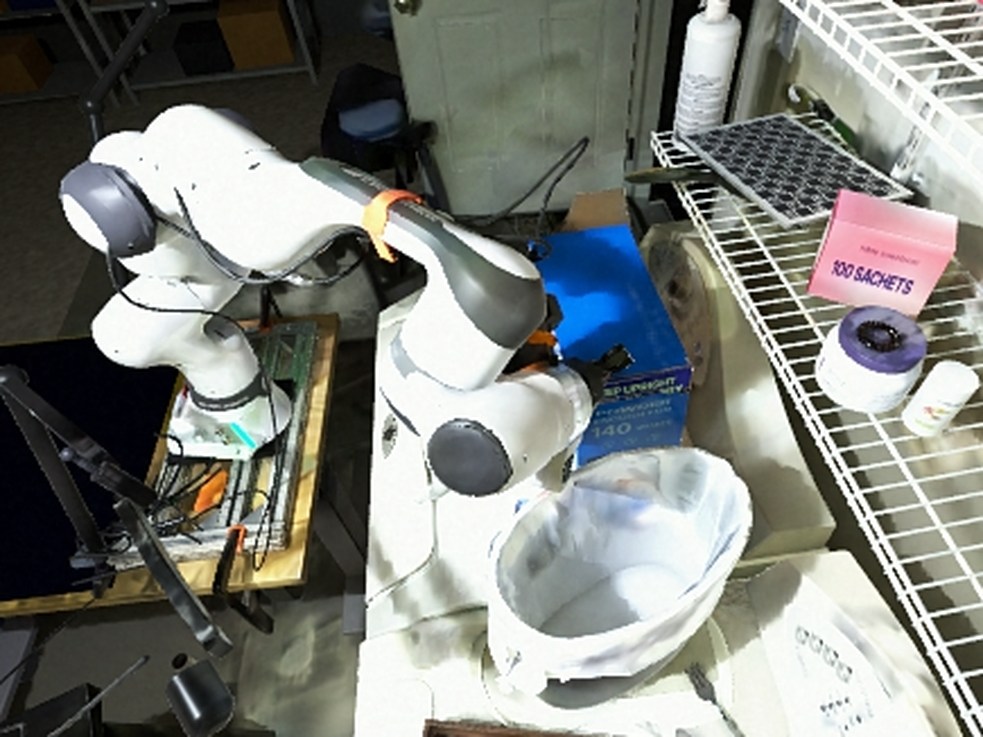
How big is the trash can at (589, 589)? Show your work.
Actual size ≈ 34.6 cm
Edge pixels: (499, 680), (720, 459)
Size in the image = sqrt((720 - 499)^2 + (680 - 459)^2) = 313 px
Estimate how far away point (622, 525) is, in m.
0.84
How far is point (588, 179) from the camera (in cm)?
256.4
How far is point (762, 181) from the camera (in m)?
0.93
